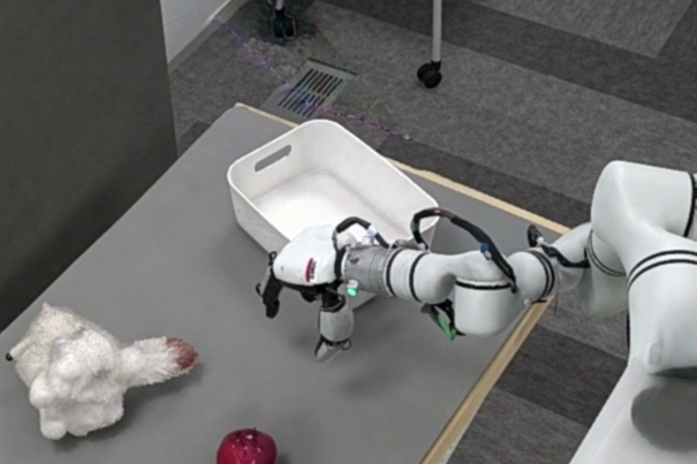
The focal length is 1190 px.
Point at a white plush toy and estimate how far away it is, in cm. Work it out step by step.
Position in the image: (62, 377)
Opposite edges: (80, 435), (109, 330)
Span in the image = sqrt((109 - 80)**2 + (435 - 330)**2) = 109 px
Physical span ~ 14.0 cm
Depth = focal length * physical span / span in the image = 1190 * 14.0 / 109 = 152.8 cm
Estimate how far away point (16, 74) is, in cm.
176.7
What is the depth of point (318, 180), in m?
1.843
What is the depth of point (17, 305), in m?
2.004
